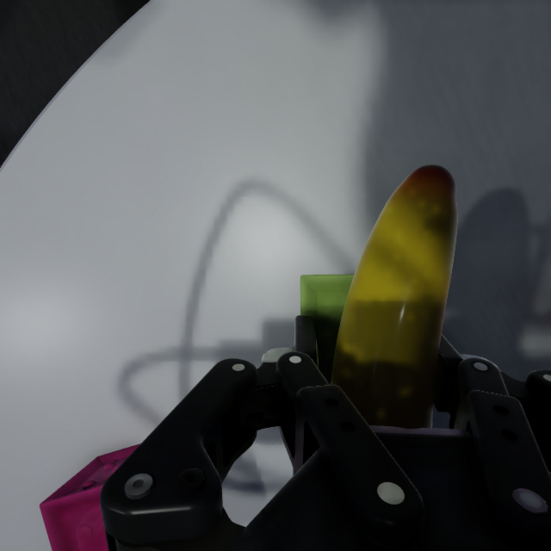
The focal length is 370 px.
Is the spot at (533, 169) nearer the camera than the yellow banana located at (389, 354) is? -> No
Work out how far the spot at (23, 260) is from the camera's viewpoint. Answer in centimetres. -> Its depth is about 24.1 centimeters.
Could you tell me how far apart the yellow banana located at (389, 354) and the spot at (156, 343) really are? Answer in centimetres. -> Somewhere around 15.8 centimeters.
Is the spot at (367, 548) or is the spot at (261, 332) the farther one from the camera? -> The spot at (261, 332).
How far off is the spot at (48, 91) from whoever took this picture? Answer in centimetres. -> The spot at (48, 91) sits about 103.4 centimeters away.
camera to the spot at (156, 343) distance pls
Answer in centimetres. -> I'd say 23.4 centimeters.
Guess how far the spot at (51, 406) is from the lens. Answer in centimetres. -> The depth is 23.7 centimeters.
